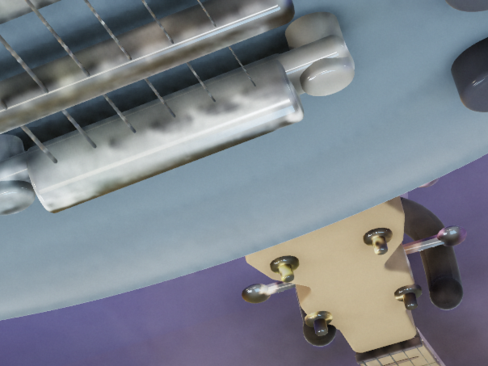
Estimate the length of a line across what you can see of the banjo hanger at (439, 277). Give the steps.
Real size ≈ 1.6 cm
Edges: (427, 281), (460, 273)
Size in the image = √((460 - 427)² + (281 - 273)²) = 34 px
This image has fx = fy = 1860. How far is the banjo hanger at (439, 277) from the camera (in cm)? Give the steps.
Depth = focal length × real size / size in the image = 1860 × 1.6 / 34 = 87.5 cm
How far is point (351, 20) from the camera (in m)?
0.444
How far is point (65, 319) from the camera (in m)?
1.071
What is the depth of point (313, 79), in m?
0.432
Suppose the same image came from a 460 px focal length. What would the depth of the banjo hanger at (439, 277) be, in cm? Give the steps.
Depth = focal length × real size / size in the image = 460 × 1.6 / 34 = 21.6 cm
